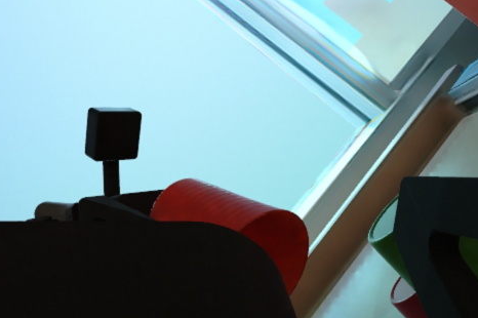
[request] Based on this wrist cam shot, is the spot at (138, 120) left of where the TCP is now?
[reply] yes
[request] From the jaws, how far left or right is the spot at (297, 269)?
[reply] right: 75 mm
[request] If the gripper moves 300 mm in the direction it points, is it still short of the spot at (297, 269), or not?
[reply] no
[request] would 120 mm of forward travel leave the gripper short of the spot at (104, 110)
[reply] yes
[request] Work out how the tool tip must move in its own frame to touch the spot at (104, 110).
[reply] left: 58 mm, down: 57 mm, forward: 303 mm
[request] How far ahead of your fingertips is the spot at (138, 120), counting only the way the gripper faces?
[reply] ~312 mm
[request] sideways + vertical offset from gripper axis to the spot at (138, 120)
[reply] left: 30 mm, down: 69 mm
